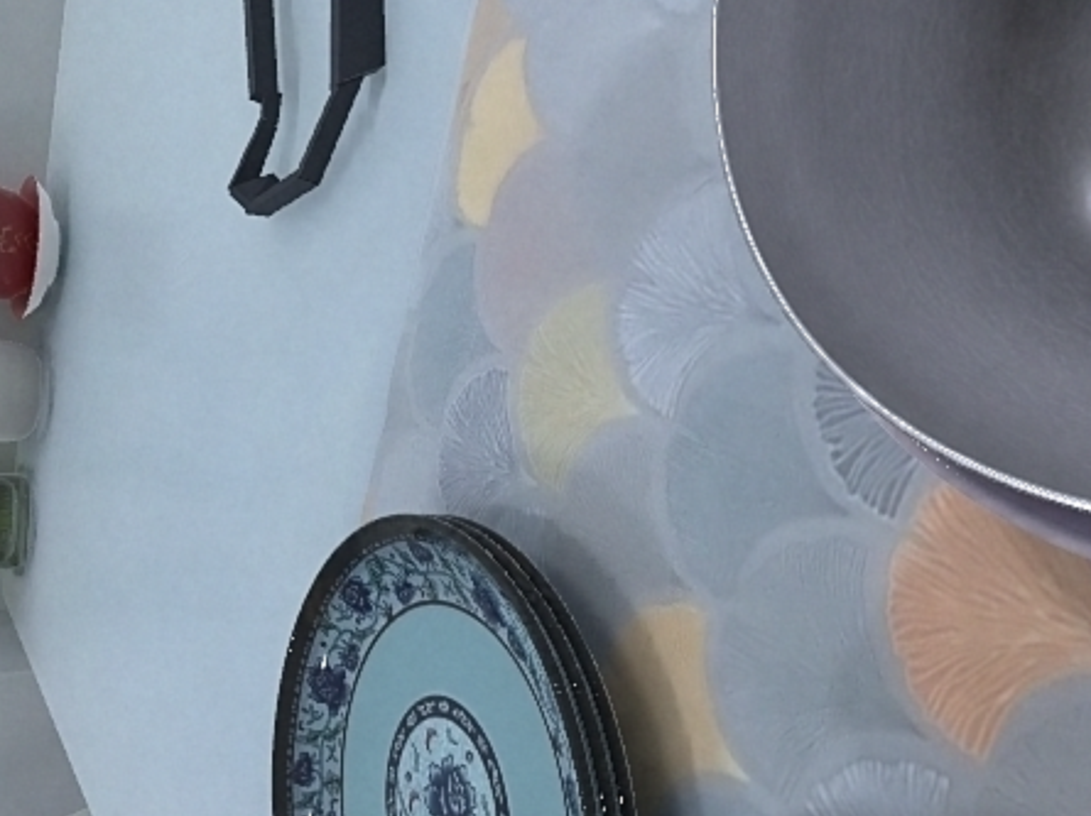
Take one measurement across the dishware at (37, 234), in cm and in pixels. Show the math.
True size ≈ 9.7 cm
Edges: (31, 311), (42, 189)
Apparent size = √((42 - 31)² + (311 - 189)²) = 122 px
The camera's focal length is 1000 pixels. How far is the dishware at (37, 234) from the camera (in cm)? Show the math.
Depth = focal length · true size / apparent size = 1000 · 9.7 / 122 = 79.5 cm
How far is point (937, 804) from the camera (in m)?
0.193
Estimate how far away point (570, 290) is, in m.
0.290
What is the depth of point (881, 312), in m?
0.135
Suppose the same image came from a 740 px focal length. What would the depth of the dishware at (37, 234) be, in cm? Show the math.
Depth = focal length · true size / apparent size = 740 · 9.7 / 122 = 58.8 cm
